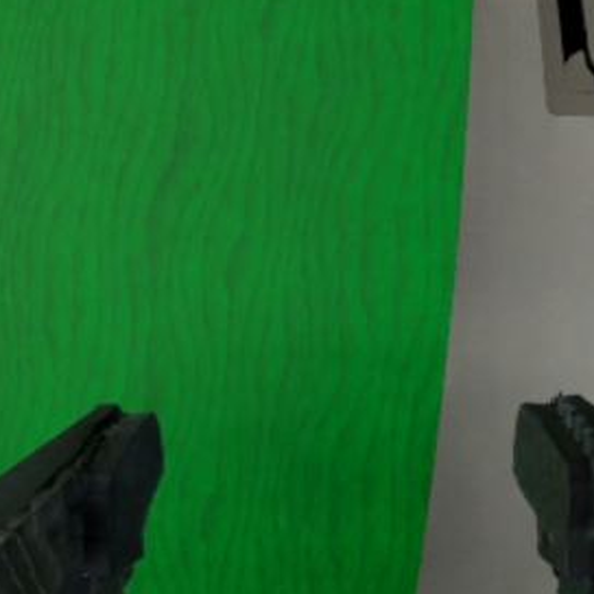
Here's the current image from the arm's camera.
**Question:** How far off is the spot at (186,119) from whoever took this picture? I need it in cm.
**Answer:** About 16.0 cm.

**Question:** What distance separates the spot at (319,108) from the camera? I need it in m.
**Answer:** About 0.157 m.

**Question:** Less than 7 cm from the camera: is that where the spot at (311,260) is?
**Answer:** No.

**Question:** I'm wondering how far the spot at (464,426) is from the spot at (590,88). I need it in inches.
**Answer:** About 5.9 in.

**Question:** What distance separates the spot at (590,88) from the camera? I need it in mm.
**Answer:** About 245 mm.

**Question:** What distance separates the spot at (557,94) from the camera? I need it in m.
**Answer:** About 0.246 m.

